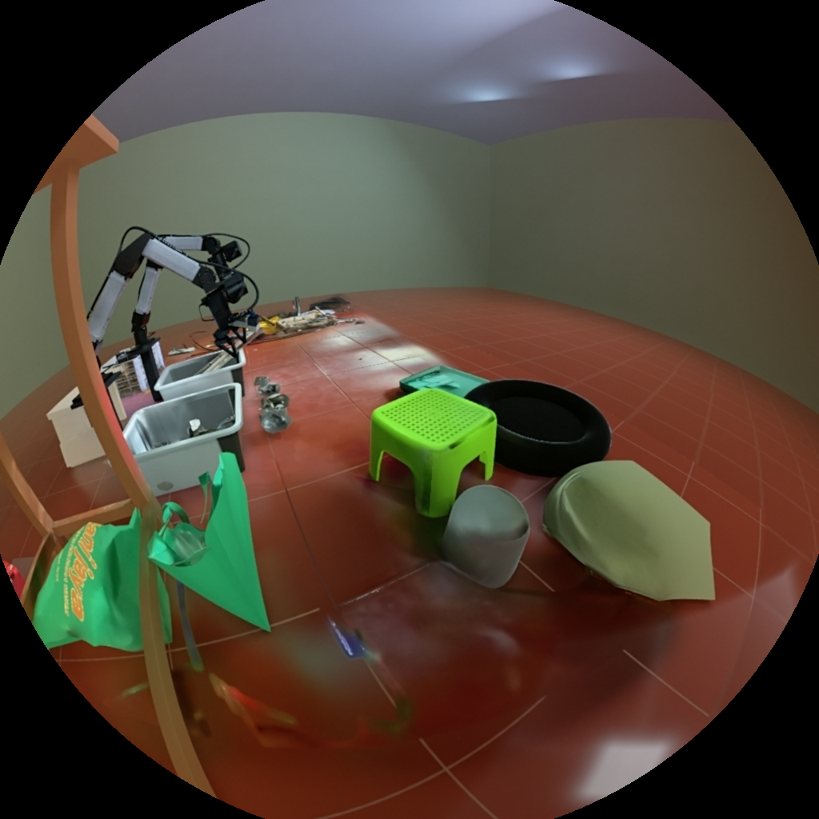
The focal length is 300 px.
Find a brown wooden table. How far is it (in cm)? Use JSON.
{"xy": [94, 393], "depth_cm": 28.2}
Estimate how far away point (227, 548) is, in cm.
29.3
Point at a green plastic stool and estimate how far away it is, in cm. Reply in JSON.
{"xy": [400, 425], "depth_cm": 56.6}
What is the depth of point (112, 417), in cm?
32.8
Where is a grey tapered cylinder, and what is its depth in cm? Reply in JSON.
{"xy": [491, 561], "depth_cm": 39.9}
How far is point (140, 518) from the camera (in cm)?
37.7
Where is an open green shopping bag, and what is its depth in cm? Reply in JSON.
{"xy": [184, 556], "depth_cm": 33.9}
